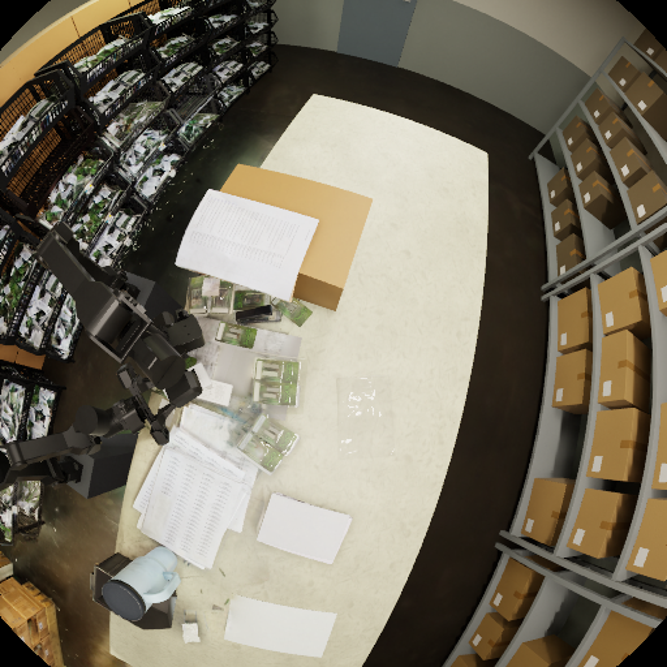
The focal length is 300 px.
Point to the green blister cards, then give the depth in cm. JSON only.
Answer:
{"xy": [254, 375], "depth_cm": 69.8}

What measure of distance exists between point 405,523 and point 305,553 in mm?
273

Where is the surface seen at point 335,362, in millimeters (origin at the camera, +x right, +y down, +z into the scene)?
(5, 75, 764)

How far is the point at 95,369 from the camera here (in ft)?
5.195

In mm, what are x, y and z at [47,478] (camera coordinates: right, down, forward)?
(-709, 360, 441)

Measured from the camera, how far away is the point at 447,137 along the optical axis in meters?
1.050

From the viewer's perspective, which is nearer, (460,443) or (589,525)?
(589,525)

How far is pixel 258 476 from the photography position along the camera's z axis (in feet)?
2.209

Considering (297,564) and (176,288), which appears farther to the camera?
(176,288)

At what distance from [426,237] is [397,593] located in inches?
42.48

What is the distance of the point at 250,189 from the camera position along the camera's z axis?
69.1cm

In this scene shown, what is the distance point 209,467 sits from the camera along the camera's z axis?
2.125ft

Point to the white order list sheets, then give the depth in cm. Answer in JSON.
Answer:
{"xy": [231, 239], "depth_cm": 64.1}

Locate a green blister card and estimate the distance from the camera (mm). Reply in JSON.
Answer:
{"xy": [246, 339], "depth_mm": 751}

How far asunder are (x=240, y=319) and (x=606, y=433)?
1900mm

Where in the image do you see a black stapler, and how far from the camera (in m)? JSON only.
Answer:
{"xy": [241, 318], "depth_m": 0.737}

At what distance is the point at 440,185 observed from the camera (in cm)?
96.0

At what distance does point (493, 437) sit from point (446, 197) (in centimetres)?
157.8

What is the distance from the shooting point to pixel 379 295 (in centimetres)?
82.3

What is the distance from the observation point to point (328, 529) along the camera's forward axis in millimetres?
637

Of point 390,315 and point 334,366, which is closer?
point 334,366

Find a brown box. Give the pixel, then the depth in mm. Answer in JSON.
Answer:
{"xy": [318, 278], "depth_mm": 645}
